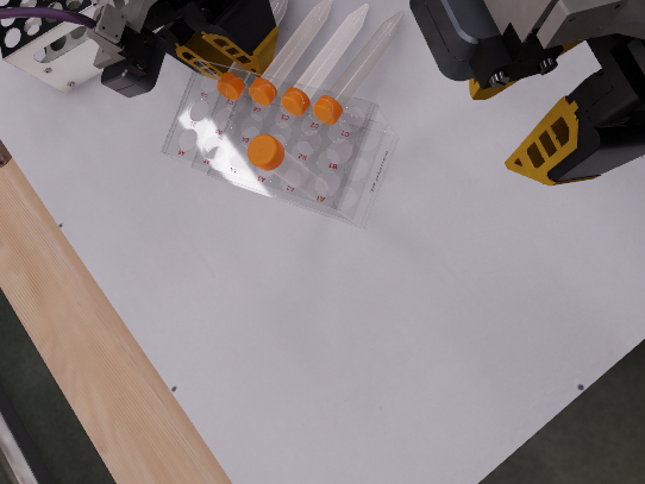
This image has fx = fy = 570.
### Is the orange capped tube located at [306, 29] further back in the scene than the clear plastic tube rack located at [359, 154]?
yep

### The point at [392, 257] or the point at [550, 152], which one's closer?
point at [550, 152]

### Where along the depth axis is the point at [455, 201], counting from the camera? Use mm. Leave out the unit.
430

